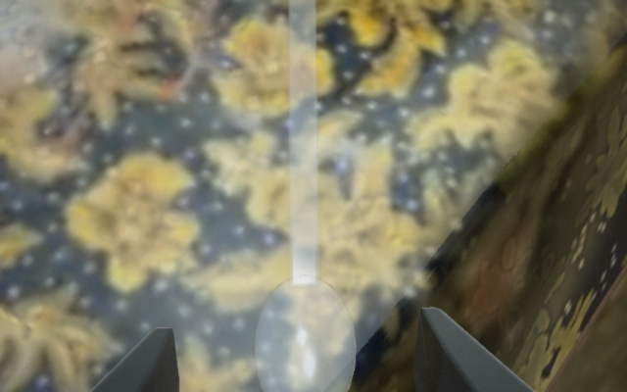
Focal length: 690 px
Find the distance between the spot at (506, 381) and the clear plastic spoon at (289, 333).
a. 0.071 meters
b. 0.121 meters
a
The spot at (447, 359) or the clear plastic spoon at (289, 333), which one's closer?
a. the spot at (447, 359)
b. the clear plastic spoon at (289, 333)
a
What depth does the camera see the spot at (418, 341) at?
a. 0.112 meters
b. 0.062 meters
a
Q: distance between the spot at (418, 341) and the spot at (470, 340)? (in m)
0.018 meters
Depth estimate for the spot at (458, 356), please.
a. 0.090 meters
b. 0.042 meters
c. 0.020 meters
a
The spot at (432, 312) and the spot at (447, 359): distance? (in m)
0.016 meters
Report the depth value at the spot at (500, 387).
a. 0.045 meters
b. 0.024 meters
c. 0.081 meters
c
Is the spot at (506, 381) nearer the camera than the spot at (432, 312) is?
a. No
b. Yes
b
